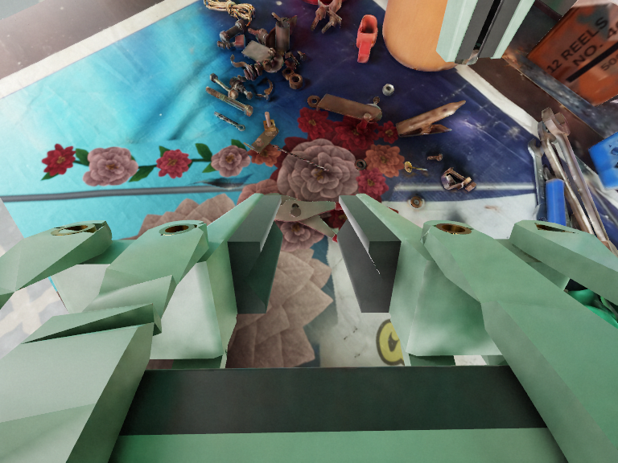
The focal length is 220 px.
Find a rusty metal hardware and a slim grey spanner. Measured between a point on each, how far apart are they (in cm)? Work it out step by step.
Rusty metal hardware: pixel (448, 181), depth ≈ 26.7 cm
Slim grey spanner: pixel (539, 213), depth ≈ 26.1 cm
Gap across the image ≈ 11.2 cm
Depth gap = 26.7 - 26.1 = 0.6 cm
Distance = sqrt(gap across the image^2 + depth gap^2) = sqrt(11.2^2 + 0.6^2) = 11.2 cm
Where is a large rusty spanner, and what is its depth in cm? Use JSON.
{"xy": [555, 125], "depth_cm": 26.2}
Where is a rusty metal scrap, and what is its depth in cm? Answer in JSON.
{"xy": [420, 128], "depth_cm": 27.5}
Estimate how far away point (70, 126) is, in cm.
26.8
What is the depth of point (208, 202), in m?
0.253
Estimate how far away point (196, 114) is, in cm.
28.0
